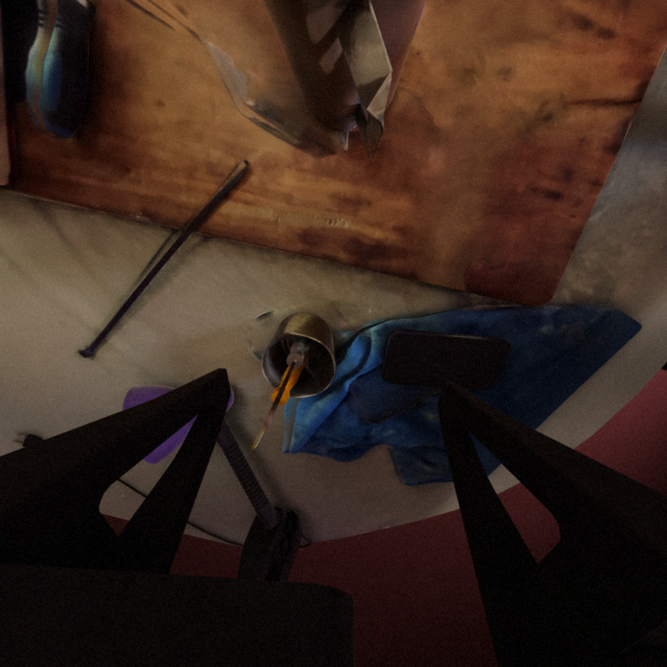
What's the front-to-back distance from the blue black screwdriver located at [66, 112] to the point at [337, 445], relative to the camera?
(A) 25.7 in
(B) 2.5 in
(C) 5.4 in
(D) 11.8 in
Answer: C
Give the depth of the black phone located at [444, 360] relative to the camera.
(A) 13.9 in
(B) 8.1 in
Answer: A
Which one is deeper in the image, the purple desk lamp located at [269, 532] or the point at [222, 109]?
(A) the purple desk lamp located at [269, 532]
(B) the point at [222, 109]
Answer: A
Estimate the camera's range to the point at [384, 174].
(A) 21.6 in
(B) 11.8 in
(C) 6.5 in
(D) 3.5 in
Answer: B
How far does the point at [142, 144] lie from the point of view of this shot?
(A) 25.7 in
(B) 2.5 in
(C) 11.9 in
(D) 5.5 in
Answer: C
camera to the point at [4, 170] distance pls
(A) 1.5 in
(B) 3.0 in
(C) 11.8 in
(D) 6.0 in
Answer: C
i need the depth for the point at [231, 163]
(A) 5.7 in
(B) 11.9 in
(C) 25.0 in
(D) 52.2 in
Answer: B
